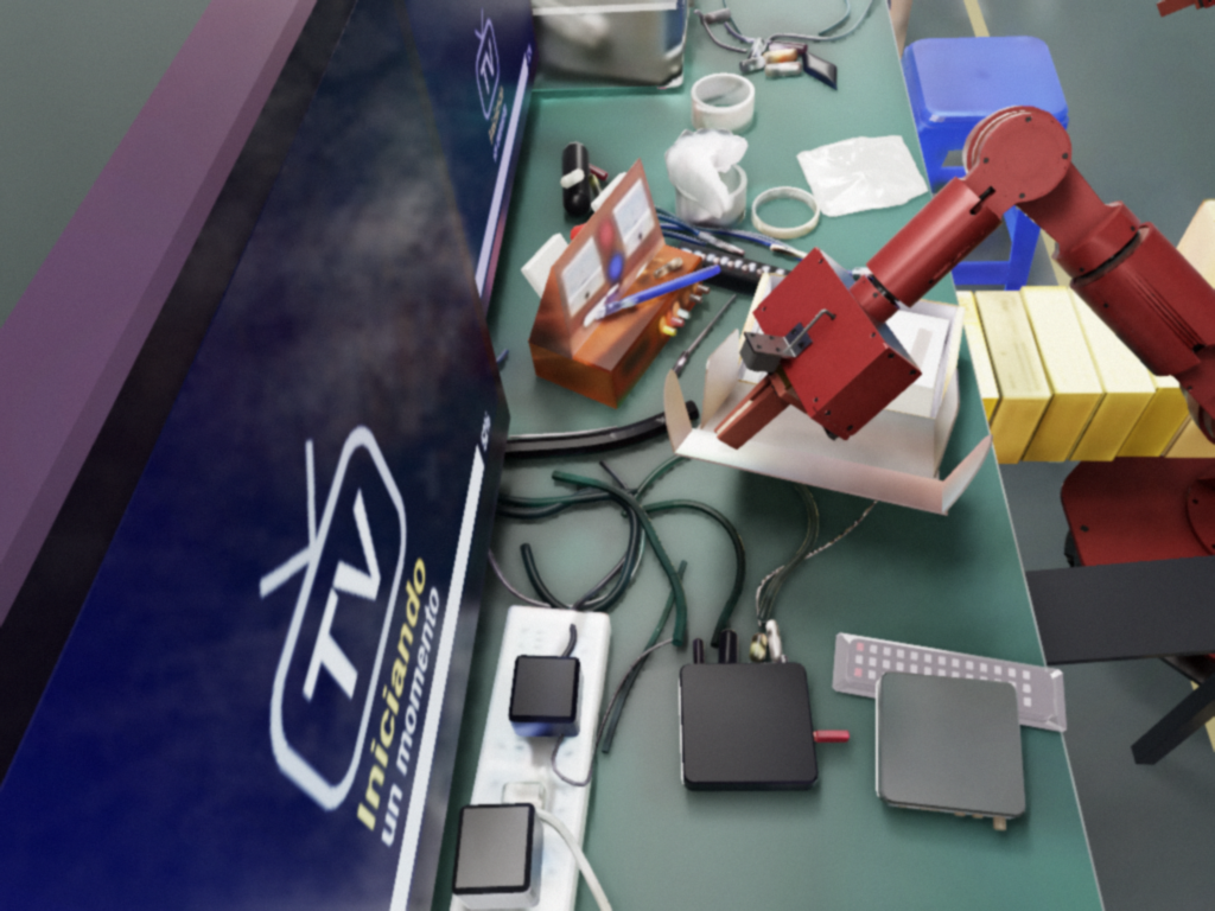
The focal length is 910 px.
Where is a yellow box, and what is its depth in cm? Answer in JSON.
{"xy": [1021, 350], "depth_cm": 135.0}
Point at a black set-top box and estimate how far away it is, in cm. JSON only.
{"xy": [767, 749], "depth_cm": 73.5}
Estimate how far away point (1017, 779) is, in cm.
69.9
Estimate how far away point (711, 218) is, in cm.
113.7
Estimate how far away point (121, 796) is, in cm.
29.2
